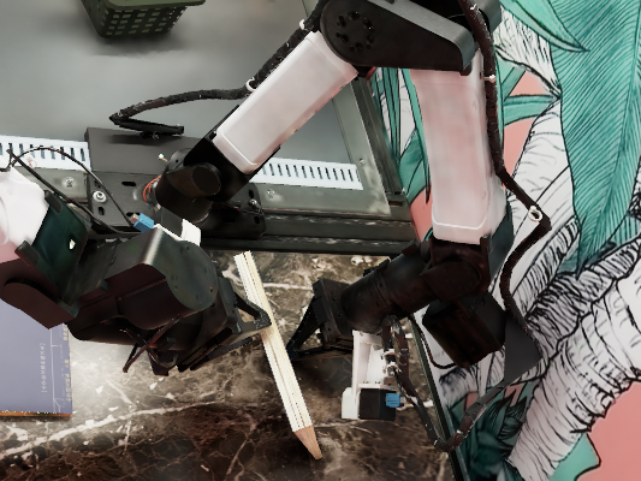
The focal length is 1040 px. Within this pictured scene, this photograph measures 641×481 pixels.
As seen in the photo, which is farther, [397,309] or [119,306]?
[397,309]

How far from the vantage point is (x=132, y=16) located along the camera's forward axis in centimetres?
122.0

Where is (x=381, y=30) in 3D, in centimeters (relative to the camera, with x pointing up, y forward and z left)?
(16.8, 82.9, -4.9)

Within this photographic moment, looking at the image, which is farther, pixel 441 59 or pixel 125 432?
pixel 125 432

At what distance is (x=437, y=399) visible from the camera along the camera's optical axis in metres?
1.239

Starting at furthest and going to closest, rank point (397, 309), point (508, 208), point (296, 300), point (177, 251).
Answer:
point (296, 300) → point (397, 309) → point (508, 208) → point (177, 251)

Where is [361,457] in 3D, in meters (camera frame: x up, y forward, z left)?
(-0.227, 1.086, -0.043)

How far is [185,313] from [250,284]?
0.697ft

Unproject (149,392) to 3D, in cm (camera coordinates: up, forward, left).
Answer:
(-15.0, 101.9, 16.8)

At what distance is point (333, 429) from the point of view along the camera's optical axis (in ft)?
3.573

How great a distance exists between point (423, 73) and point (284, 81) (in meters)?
0.146

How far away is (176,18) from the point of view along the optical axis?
128.9 cm

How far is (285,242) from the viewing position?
1198 mm

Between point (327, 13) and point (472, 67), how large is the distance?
0.410 feet

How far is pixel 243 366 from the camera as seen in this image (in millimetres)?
1082

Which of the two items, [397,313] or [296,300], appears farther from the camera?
[296,300]

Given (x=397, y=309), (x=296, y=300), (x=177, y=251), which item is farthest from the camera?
(x=296, y=300)

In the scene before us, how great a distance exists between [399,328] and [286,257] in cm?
22.6

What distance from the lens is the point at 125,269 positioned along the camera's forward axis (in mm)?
781

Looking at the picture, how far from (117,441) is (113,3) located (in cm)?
50.1

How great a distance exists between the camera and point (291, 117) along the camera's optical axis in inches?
37.65

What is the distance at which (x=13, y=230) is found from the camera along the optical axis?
2.482ft

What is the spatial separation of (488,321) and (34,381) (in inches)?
17.12
